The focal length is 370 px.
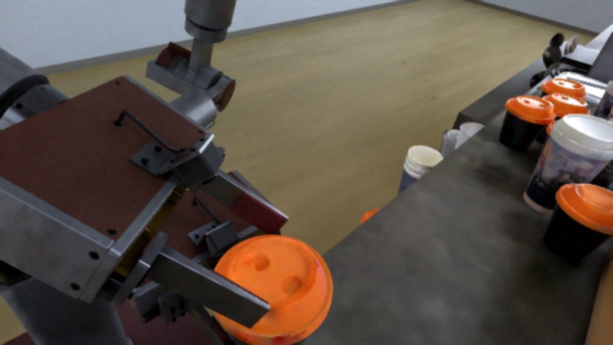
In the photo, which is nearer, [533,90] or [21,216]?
[21,216]

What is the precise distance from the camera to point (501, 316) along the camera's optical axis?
0.441m

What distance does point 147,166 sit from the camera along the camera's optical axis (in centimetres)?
22.7

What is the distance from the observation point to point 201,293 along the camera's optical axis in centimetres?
21.8

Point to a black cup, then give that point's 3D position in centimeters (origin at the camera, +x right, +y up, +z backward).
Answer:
[561,240], at (35.3, -9.3, -51.2)

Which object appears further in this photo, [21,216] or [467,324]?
[467,324]

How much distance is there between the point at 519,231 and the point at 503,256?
7.0 cm

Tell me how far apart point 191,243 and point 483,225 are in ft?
1.436

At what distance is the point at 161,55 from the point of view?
711 millimetres

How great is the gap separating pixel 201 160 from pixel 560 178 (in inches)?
21.80

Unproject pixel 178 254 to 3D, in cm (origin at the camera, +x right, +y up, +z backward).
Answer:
(-7.3, -4.6, -21.0)

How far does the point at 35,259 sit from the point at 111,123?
0.309 ft

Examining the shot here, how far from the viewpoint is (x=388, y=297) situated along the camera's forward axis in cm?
44.6

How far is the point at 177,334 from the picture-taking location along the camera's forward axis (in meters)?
1.144

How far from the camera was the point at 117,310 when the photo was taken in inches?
46.72

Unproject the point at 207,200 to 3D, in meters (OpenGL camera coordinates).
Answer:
(-0.100, -0.029, -0.375)

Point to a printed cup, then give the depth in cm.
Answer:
[563,167], 54.2 cm

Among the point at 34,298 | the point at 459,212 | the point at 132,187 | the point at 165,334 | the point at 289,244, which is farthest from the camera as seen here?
the point at 165,334

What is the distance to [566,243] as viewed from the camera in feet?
1.669
